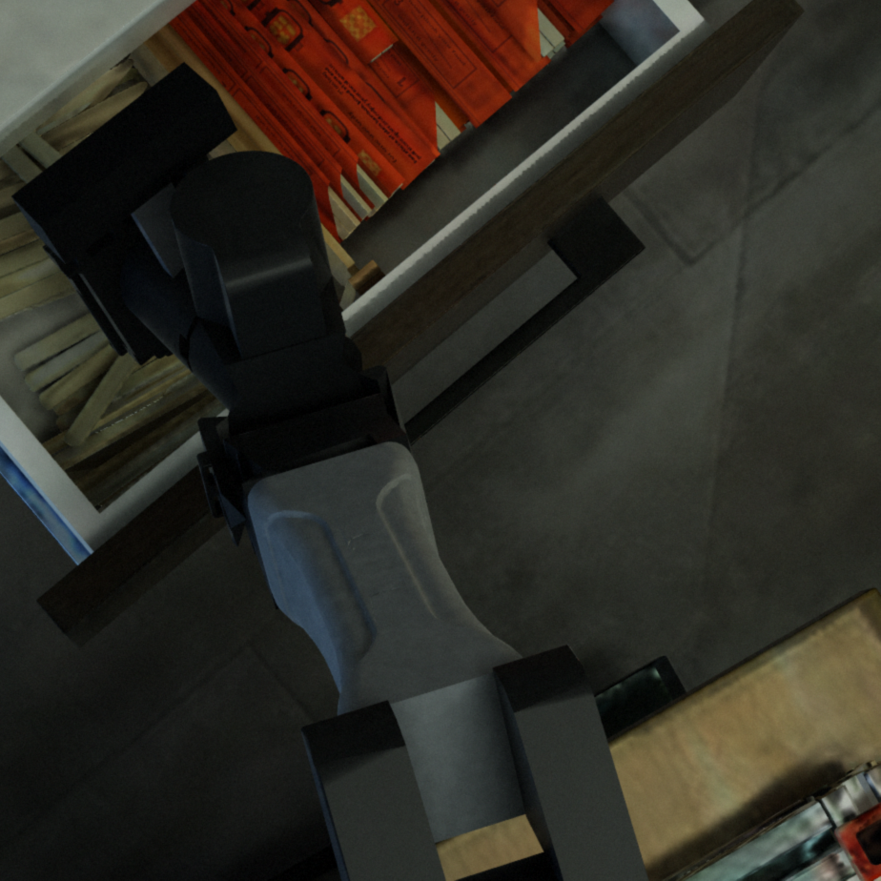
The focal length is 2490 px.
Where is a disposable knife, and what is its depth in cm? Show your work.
Position in the image: (94, 347)
Endpoints: (49, 334), (83, 386)
Size in pixels = sqrt((83 - 49)^2 + (386 - 334)^2) = 62 px
True size: about 3.0 cm
Distance from the camera = focal length * true size / size in pixels = 2490 * 3.0 / 62 = 120.5 cm
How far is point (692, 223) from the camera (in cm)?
198.5
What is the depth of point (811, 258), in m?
1.988
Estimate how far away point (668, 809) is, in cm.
120.1
